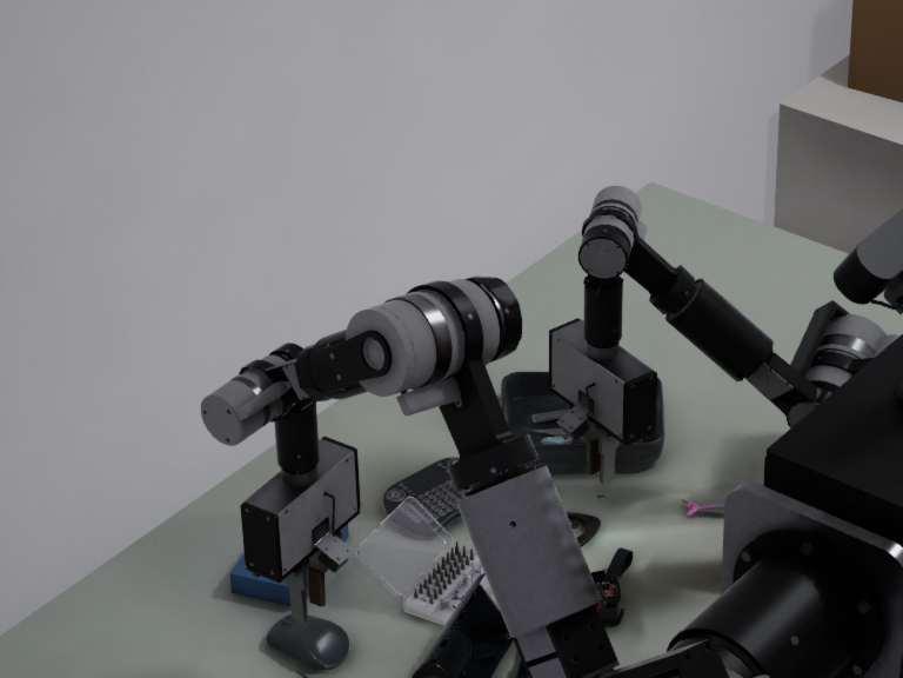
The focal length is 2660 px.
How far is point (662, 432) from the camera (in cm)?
316.3
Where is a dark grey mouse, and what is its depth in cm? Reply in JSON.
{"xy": [305, 646], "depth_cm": 287.5}
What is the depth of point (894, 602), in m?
2.333
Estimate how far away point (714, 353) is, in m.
2.998
